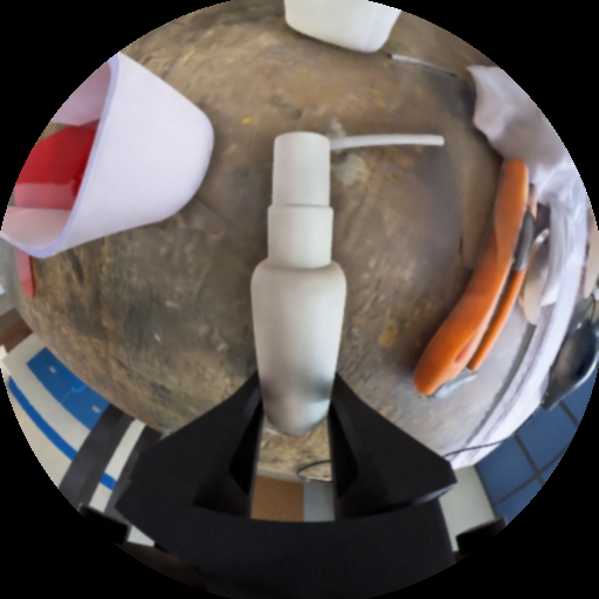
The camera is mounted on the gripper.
Q1. Camera distance of the white bottle at pixel column 308, row 303?
1. 22.1 inches
2. 10.3 inches
3. 4.9 inches
4. 2.3 inches
A1. 4.

Q2. So how far away from us is the white sheets at pixel column 511, row 387 in this picture?
1. 2.5 inches
2. 4.7 inches
A2. 2.

Q3. Is the orange utility knife at pixel column 484, row 291 in excess of 6 inches from the lens?
1. Yes
2. No
A3. 2.

Q4. dist the white bottle at pixel column 308, row 303 to point column 192, row 217?
1. 1.2 inches
2. 2.5 inches
3. 5.2 inches
A4. 2.

Q5. How far back from the lens is point column 192, row 217?
1. 2.1 inches
2. 3.1 inches
3. 4.4 inches
A5. 2.

Q6. What margin of depth does point column 229, row 303 have over point column 364, row 184?
1. 1.4 inches
2. 0.9 inches
A6. 2.

